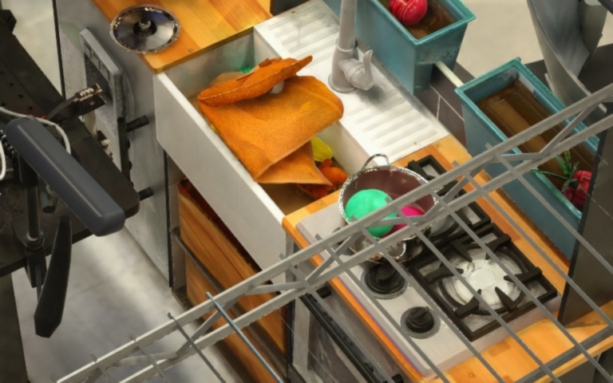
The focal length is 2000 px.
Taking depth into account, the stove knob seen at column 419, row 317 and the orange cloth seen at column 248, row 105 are 0.43 m apart.
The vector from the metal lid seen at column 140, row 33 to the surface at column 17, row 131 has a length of 0.74 m.
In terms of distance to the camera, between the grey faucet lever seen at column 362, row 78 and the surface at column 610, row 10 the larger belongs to the grey faucet lever seen at column 362, row 78.
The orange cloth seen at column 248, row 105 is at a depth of 2.74 m.
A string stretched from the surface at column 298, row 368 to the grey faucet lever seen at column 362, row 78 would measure 0.44 m.
